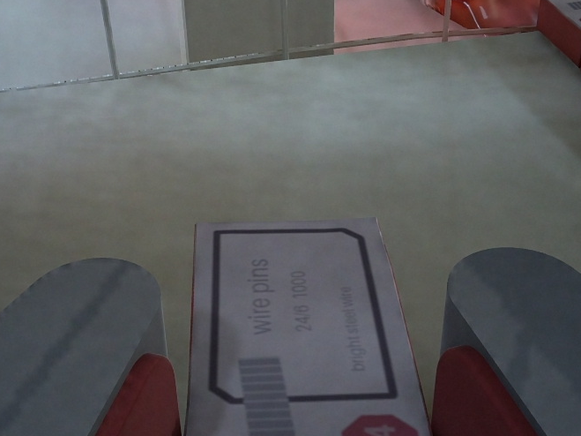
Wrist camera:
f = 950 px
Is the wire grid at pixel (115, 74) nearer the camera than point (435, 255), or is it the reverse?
point (435, 255)
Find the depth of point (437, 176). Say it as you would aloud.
twenty-nine centimetres
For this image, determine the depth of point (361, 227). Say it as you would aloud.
eighteen centimetres
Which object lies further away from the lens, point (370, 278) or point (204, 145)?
point (204, 145)
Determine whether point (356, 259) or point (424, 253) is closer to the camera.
point (356, 259)
